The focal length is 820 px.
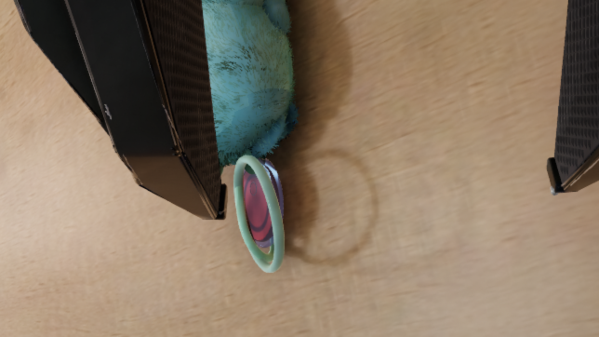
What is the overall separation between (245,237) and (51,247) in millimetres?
158

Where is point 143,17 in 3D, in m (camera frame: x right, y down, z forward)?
(-0.015, -0.014, 0.080)

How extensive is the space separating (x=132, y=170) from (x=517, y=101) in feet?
0.501

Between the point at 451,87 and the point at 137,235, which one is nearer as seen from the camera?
the point at 451,87

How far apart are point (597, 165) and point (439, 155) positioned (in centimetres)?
13.7

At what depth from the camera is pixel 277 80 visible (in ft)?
0.859

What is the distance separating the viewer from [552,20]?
0.222 meters

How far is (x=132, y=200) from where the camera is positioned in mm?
351

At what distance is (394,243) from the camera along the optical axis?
0.255 metres

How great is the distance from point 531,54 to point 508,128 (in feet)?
0.069

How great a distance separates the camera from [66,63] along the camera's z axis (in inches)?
3.65

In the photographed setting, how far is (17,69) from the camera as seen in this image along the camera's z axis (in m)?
0.423

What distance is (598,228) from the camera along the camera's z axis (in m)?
0.210

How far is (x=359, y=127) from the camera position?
0.875ft

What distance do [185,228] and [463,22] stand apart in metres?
0.142

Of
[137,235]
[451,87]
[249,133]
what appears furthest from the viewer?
[137,235]

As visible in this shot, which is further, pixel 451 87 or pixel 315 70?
pixel 315 70

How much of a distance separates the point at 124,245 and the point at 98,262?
0.021 metres

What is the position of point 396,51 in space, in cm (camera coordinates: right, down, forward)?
(3.0, -3.6, 25.8)

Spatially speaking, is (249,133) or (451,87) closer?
(451,87)

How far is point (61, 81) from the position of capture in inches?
15.48

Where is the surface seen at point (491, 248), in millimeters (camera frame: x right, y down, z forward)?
(54, 22, 231)

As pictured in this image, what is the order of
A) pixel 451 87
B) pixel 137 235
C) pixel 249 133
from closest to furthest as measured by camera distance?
1. pixel 451 87
2. pixel 249 133
3. pixel 137 235
